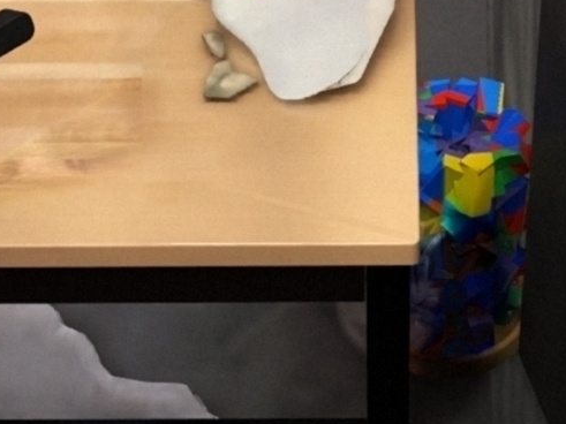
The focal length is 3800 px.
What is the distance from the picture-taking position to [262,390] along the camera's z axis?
5.455 metres

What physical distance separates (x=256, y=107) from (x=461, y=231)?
93.5 cm

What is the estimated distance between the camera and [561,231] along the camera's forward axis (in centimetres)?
504.1

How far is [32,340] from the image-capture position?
17.687ft

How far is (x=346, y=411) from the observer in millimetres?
5426

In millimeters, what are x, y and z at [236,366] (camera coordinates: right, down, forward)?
(-67, 224, 5485)

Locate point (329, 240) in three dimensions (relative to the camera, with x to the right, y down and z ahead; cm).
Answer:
(5.1, 3.2, 424.4)

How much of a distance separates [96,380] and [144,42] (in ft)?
3.266

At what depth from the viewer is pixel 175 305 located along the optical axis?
5.567 m

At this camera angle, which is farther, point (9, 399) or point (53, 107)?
point (9, 399)

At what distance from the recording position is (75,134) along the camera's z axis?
4.368 meters

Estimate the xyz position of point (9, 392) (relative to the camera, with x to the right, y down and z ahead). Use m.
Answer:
(-0.387, 0.256, 5.388)

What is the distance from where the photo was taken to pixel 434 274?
17.432 feet

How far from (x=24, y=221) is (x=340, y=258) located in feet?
1.173

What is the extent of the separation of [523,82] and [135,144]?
1.631m

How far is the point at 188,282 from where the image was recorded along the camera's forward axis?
431.4cm

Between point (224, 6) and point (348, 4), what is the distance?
0.486 feet

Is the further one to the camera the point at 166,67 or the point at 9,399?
the point at 9,399

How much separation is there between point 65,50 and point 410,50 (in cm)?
40.6

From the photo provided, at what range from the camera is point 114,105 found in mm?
4399
